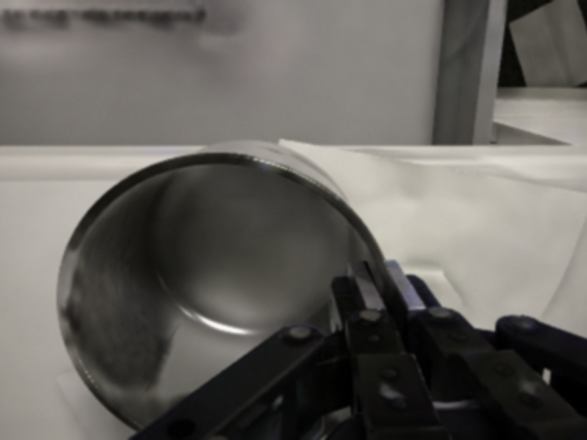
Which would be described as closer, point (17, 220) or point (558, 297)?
point (17, 220)

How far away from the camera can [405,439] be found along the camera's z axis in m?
0.076

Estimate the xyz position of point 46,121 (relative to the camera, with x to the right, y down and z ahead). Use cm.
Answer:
(-21.5, -8.6, 44.2)

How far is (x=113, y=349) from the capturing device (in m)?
0.174

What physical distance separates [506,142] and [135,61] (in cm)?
32.5

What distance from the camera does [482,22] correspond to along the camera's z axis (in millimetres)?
381

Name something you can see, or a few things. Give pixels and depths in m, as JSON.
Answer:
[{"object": "paper towel", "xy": [558, 46], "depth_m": 1.113}]

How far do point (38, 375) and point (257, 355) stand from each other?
0.785 feet

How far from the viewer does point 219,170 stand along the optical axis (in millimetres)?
205

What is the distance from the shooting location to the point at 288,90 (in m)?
0.445

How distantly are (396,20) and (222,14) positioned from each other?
5.82 inches

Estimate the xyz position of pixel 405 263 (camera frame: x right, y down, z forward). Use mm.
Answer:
(62, 24, 280)

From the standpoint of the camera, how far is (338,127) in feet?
1.502

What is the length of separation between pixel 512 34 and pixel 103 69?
0.965 metres

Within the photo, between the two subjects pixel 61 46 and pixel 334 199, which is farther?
pixel 61 46

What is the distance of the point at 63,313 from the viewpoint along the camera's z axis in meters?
0.152

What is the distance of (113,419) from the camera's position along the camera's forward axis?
303 millimetres

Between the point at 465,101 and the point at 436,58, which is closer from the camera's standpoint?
the point at 465,101
